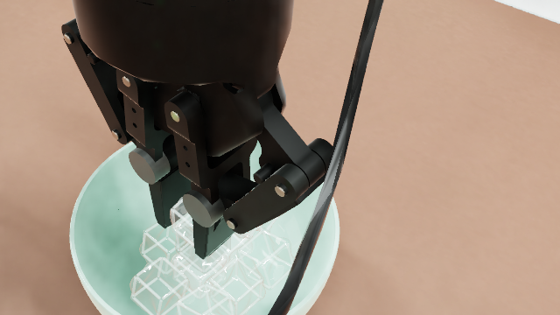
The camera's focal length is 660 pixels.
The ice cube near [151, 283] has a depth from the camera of 0.337 m.
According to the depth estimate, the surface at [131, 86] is 0.247 m from the camera.
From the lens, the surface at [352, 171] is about 0.442 m away.
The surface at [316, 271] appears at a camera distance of 0.350 m.
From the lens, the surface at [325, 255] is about 0.346 m away.
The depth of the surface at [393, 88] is 0.499 m.
